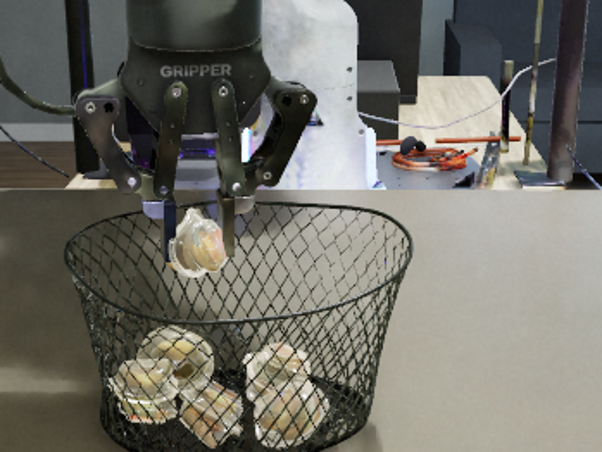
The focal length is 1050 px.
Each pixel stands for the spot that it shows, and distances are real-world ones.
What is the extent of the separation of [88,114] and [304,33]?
635 mm

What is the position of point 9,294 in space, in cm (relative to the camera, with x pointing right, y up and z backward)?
(-23.0, -5.4, -82.0)

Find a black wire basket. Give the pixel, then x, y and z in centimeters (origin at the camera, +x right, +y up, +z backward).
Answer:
(78, 282), at (-11.7, -2.9, -54.8)

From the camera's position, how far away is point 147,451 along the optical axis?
582 millimetres

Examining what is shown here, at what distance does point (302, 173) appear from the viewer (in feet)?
3.988

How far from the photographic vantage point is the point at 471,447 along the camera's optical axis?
596mm

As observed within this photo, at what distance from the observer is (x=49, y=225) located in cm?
98.8

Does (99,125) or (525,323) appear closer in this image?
(99,125)

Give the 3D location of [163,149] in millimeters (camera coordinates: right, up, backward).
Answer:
(-76, 42, -578)

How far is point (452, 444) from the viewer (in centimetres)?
59.9

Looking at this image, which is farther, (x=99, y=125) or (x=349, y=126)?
(x=349, y=126)

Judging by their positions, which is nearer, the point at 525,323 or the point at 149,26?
the point at 149,26

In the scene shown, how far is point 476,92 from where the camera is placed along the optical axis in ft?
6.950

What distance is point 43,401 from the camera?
2.125 feet

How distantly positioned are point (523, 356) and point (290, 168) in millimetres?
553

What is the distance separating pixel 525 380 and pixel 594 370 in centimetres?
5.0

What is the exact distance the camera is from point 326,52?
1180 mm

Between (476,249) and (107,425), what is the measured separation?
426 mm
